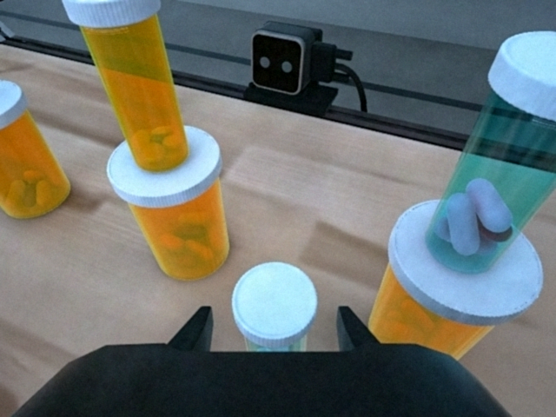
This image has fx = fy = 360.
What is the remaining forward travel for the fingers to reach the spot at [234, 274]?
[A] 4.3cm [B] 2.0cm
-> [A]
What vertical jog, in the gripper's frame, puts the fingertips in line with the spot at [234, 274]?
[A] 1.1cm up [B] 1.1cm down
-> [B]
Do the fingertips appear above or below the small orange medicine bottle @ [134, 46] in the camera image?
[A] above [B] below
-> [B]
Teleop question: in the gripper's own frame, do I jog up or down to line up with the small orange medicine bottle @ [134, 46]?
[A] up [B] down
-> [A]
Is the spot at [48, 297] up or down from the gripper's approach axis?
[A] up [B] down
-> [B]
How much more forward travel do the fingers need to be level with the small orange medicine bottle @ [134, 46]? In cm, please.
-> 0.7cm
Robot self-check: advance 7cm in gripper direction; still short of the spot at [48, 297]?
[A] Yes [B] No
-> [B]
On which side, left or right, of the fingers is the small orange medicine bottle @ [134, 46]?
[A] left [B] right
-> [A]
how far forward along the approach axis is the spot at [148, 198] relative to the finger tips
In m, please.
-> 0.012m
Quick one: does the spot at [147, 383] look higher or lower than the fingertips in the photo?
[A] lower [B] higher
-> [A]
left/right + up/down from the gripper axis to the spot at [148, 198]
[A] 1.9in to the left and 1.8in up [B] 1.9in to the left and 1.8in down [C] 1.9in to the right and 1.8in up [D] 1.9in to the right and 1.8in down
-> [A]
